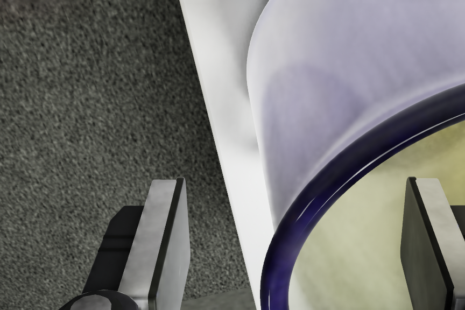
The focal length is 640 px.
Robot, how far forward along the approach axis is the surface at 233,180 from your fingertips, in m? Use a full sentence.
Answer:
Projected onto the approach axis, the distance from the fingertips to the surface at 233,180 comes to 0.065 meters.
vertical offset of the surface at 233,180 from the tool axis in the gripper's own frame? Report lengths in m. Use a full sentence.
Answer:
The up/down offset of the surface at 233,180 from the tool axis, in the end effector's frame, is 0.032 meters down.
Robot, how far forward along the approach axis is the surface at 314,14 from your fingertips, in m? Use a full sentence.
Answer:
Projected onto the approach axis, the distance from the fingertips to the surface at 314,14 comes to 0.027 meters.
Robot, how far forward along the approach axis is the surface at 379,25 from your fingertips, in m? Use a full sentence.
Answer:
Projected onto the approach axis, the distance from the fingertips to the surface at 379,25 comes to 0.009 meters.
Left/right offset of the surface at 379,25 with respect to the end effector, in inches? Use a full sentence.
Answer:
The off-center distance of the surface at 379,25 from the gripper centerline is 0.6 inches right.
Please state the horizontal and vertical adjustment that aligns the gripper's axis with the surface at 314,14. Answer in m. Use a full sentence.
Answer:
The alignment correction needed for the surface at 314,14 in the gripper frame is 0.004 meters right and 0.035 meters up.
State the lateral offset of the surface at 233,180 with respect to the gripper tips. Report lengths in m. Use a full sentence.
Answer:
Measured left/right from the fingertips, the surface at 233,180 sits 0.018 meters left.
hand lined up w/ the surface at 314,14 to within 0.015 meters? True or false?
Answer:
False
